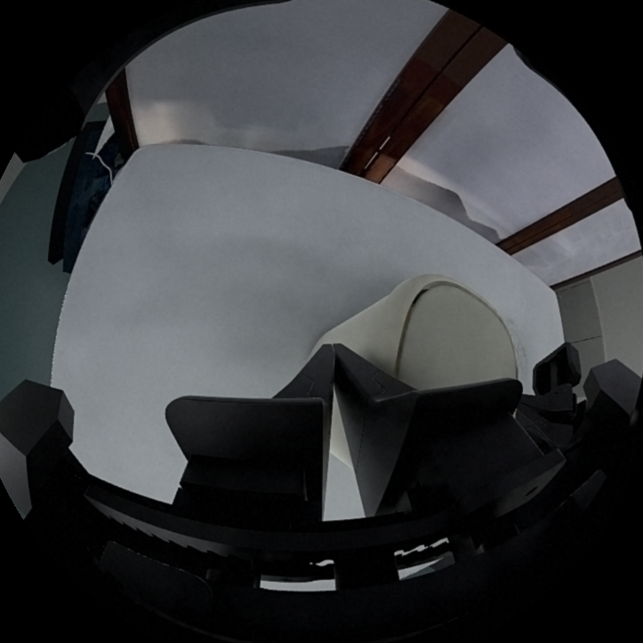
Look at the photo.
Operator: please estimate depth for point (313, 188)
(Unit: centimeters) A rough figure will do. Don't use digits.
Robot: Twenty-eight centimetres
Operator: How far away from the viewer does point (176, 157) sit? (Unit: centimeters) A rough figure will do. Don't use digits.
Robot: Twenty-two centimetres
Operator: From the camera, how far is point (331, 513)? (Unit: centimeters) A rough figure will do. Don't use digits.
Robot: Nineteen centimetres
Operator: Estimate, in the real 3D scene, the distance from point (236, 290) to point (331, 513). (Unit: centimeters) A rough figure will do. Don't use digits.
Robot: Twenty-four centimetres
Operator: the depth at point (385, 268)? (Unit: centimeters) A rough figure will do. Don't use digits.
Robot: Twenty-eight centimetres
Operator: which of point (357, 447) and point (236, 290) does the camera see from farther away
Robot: Point (236, 290)
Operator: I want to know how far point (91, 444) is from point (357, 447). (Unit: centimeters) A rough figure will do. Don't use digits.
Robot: Twenty-four centimetres
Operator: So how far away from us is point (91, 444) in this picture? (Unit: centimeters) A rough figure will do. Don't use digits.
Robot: Thirteen centimetres
